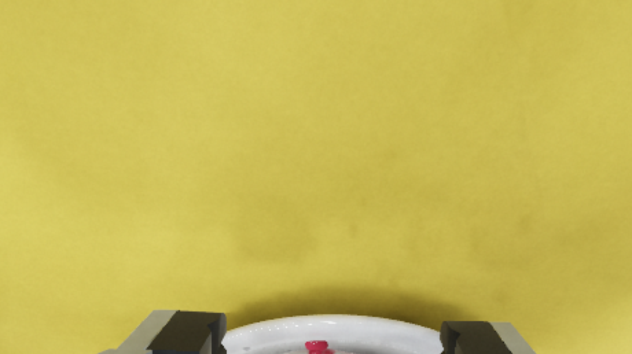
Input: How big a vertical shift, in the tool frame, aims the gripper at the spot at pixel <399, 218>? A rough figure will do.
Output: Should be 1 inch up.
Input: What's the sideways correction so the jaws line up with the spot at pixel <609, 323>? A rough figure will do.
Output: Looks like 4 inches to the right.
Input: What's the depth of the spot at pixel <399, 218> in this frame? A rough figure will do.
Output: Maybe 4 inches.
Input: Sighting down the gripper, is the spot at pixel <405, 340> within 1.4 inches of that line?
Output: yes
